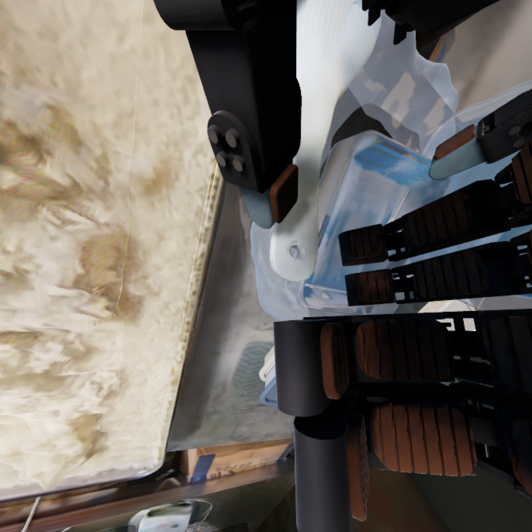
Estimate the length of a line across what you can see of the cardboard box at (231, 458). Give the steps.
True span: about 28.0 cm
Edge pixels: (180, 464), (289, 452)
Span in pixels = sqrt((289 - 180)^2 + (464 - 452)^2) = 110 px
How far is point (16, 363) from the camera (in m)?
0.122
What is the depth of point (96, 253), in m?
0.111
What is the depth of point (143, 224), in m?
0.125
